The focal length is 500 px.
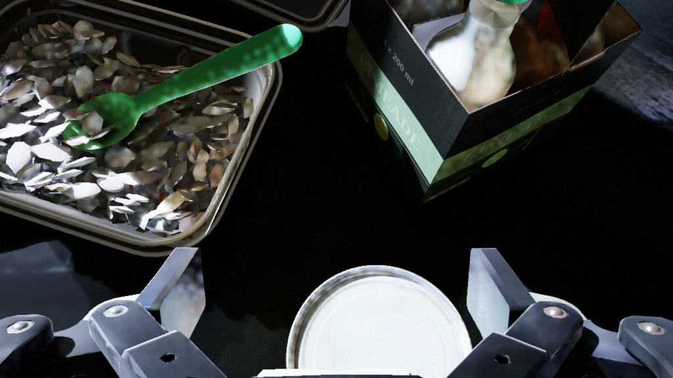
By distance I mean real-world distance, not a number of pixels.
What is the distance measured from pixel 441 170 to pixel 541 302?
0.557 ft

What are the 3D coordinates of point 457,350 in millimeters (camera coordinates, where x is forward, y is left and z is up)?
(234, -57, -76)

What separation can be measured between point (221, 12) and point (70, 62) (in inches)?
4.85

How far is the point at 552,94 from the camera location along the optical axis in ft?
0.867

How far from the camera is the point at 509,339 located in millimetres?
96

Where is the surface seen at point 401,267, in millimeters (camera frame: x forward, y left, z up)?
(310, -41, -49)

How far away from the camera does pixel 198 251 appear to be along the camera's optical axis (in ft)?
0.506

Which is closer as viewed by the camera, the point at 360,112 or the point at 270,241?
the point at 270,241

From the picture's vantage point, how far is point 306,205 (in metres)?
0.324

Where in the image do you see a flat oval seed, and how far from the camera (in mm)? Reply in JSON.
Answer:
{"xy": [102, 75], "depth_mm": 306}

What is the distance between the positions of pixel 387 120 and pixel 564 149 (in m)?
0.137

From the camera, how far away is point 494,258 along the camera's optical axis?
0.484 ft

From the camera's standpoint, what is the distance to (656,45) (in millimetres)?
404

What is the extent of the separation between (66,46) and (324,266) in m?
0.210

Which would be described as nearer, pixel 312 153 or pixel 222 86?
pixel 222 86

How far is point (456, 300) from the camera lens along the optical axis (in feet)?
0.994

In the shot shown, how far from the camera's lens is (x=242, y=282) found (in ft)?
0.983

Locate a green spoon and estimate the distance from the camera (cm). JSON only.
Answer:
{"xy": [215, 67], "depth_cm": 28.3}

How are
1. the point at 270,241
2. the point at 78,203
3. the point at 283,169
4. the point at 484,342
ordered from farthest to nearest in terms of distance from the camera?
the point at 283,169
the point at 270,241
the point at 78,203
the point at 484,342
